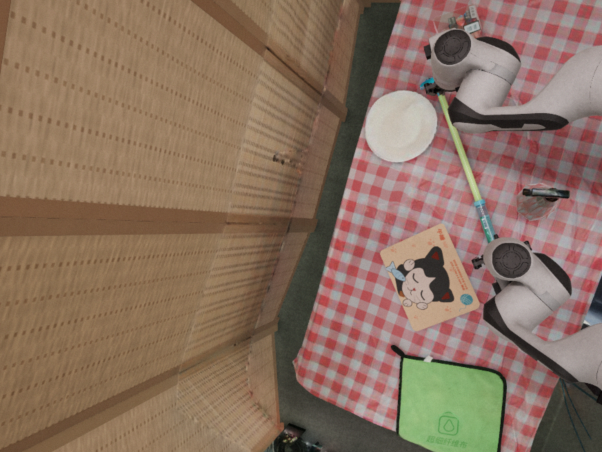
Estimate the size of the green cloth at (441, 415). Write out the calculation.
Actual size ≈ 27.5 cm
Opposite edges: (433, 451), (454, 362)
Size in the image = sqrt((454 - 433)^2 + (451 - 362)^2) = 91 px
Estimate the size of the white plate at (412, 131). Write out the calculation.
Actual size ≈ 20.6 cm
Opposite edges: (364, 126), (437, 126)
Size in the image = 437 - 364 = 73 px
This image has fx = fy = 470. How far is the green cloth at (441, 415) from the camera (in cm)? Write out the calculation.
Distance = focal length * actual size / size in the image = 470 * 27.5 / 91 = 142.0 cm
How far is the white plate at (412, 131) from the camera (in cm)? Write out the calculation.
Distance = focal length * actual size / size in the image = 470 * 20.6 / 73 = 132.6 cm
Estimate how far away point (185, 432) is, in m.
1.526
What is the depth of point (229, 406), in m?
1.813
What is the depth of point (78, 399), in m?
1.072
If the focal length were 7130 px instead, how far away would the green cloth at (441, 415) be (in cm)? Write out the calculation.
Distance = focal length * actual size / size in the image = 7130 * 27.5 / 91 = 2154.7 cm
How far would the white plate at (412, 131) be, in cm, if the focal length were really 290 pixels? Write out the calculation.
Distance = focal length * actual size / size in the image = 290 * 20.6 / 73 = 81.8 cm
